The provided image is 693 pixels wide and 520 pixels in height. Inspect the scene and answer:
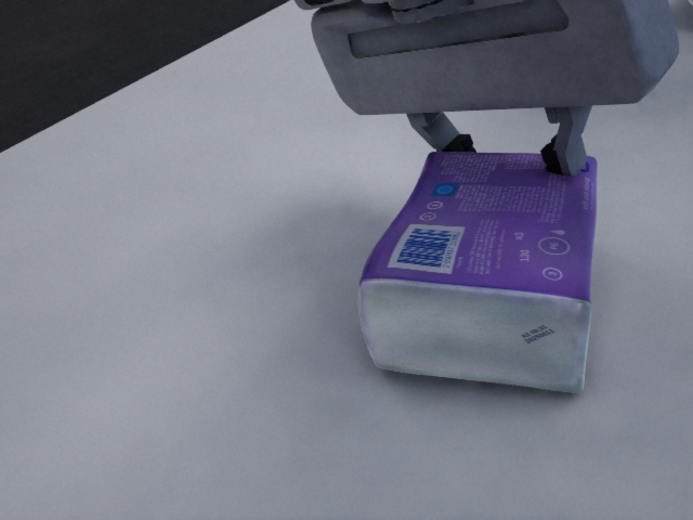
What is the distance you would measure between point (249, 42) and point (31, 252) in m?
0.412

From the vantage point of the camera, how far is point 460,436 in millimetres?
318

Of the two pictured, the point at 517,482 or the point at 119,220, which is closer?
the point at 517,482

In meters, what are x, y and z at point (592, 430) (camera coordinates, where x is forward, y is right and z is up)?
(0.309, 0.113, -0.078)

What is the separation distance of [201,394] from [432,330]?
0.432ft

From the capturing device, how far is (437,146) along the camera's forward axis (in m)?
0.414

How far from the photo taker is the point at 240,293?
429 mm

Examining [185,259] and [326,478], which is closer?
[326,478]

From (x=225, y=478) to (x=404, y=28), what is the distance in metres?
0.247

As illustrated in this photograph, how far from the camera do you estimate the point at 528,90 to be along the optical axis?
32.8cm

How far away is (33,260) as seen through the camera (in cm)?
49.7

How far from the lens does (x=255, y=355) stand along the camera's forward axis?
38.2cm

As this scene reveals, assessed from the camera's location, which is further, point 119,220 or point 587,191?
point 119,220

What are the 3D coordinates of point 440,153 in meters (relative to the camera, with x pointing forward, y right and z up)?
(0.402, 0.056, 0.064)

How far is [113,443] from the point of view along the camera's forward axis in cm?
34.7

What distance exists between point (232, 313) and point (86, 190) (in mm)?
237

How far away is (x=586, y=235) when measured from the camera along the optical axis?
1.070 ft

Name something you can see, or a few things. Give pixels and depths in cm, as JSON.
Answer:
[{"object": "purple tissue pack", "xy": [483, 280], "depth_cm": 30.6}]
